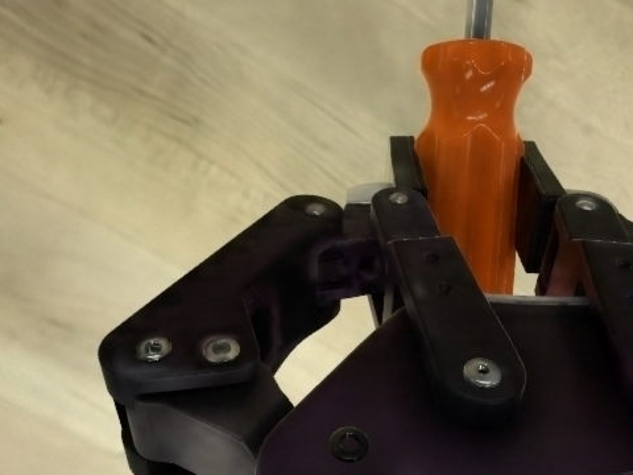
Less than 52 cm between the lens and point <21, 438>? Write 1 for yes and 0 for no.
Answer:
1
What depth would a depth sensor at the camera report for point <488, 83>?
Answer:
14.2 cm.
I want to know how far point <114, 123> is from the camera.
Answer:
22.2 cm.
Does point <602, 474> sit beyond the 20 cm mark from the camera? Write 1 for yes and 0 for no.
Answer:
0
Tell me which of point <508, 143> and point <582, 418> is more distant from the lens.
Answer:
Point <508, 143>.
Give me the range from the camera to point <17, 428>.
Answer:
24.9 cm.
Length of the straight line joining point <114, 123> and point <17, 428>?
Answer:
13.4 cm.
